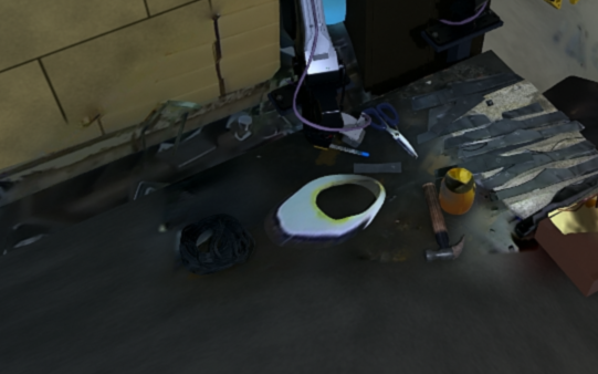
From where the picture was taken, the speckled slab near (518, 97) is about 1.9 meters away.
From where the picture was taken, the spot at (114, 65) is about 2.0 meters away.
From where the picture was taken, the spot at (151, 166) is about 2.4 meters away.
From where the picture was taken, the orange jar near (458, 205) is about 1.6 meters away.
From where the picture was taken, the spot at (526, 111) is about 1.8 meters away.
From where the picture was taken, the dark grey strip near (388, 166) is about 1.7 meters away.
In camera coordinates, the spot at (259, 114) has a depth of 2.4 meters.
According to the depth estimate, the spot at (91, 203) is 2.3 meters from the camera.
